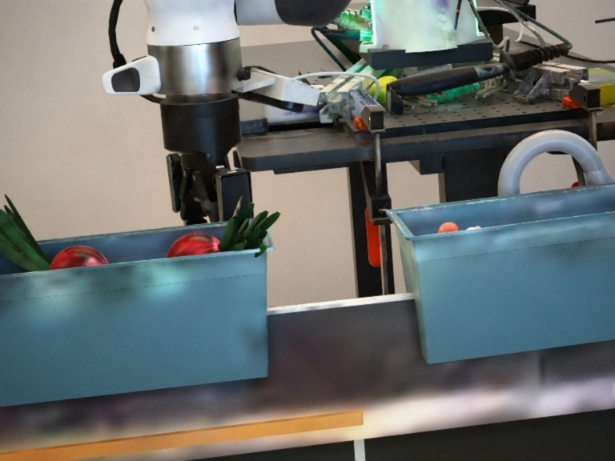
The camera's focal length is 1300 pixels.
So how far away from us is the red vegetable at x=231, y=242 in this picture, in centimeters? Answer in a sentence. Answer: The z-distance from the camera to the red vegetable at x=231, y=242 is 107.6 centimeters.
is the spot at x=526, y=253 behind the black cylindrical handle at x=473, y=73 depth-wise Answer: No
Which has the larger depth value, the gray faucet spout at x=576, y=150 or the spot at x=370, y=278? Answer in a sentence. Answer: Between the gray faucet spout at x=576, y=150 and the spot at x=370, y=278, the greater distance from the camera belongs to the spot at x=370, y=278.
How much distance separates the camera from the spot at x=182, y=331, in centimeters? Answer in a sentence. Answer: The spot at x=182, y=331 lies at roughly 108.7 centimeters from the camera.
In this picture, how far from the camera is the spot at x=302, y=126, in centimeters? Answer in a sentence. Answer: The estimated depth of the spot at x=302, y=126 from the camera is 169.5 centimeters.
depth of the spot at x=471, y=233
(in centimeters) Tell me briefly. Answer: The spot at x=471, y=233 is at a depth of 108.4 centimeters.
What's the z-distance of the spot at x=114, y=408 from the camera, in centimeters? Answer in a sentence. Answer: From where the picture was taken, the spot at x=114, y=408 is about 113.1 centimeters away.
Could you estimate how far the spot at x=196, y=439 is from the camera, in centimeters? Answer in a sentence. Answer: The camera is separated from the spot at x=196, y=439 by 114.0 centimeters.
